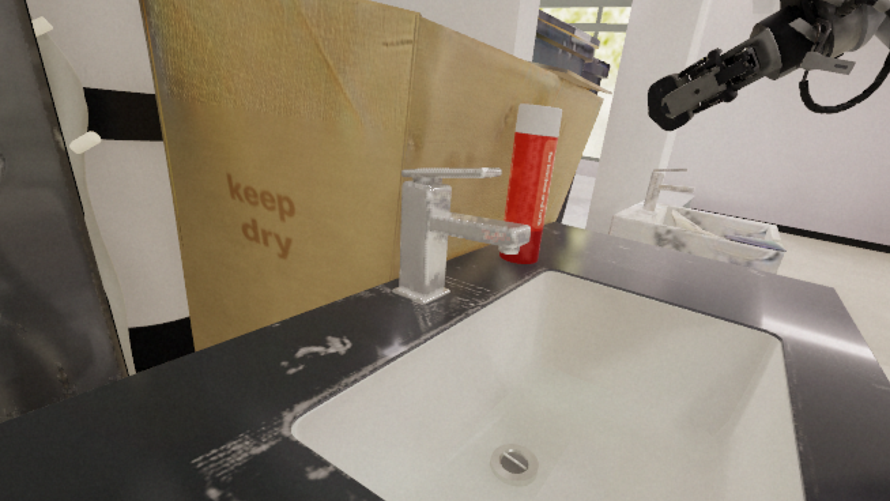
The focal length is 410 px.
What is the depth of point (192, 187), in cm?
67.4
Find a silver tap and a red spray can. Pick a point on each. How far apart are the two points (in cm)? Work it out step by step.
Silver tap: at (422, 287), depth ~ 44.5 cm
Red spray can: at (539, 150), depth ~ 54.7 cm
Offset across the image ~ 23.0 cm
Depth offset = 54.7 - 44.5 = 10.2 cm
Straight-line distance = sqrt(offset across the image**2 + depth offset**2) = sqrt(23.0**2 + 10.2**2) = 25.2 cm
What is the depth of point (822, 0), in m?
0.357
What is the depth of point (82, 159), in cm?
43.5
